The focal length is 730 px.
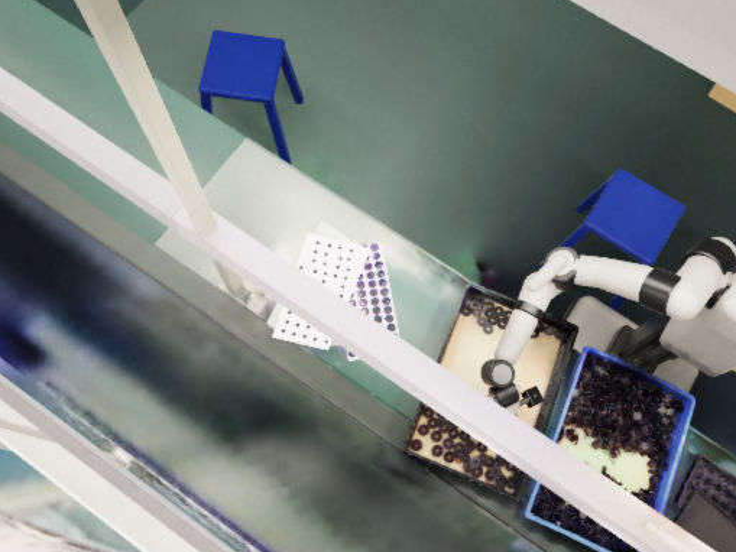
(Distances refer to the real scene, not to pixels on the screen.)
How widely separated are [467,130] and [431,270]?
117.0 centimetres

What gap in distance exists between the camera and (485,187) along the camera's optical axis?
9.448 ft

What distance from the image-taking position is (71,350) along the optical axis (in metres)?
1.884

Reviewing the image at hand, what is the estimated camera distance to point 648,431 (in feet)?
6.003

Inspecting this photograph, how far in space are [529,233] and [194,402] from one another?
152.5cm

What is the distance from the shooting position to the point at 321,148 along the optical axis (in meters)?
2.918

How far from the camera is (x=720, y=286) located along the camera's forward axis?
1.503 m

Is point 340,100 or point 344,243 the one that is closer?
point 344,243

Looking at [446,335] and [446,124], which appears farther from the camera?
[446,124]

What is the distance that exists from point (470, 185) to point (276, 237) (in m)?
1.133

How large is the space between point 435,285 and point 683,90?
1794 millimetres

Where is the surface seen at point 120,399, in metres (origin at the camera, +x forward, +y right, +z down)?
(1.847, -0.618, 0.309)

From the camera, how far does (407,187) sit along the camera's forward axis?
2871 millimetres

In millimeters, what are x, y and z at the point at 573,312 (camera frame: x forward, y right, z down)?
(2544, 726, 129)

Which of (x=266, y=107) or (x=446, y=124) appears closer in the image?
(x=266, y=107)

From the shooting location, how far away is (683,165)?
2.933 metres

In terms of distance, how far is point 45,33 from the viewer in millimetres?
2189
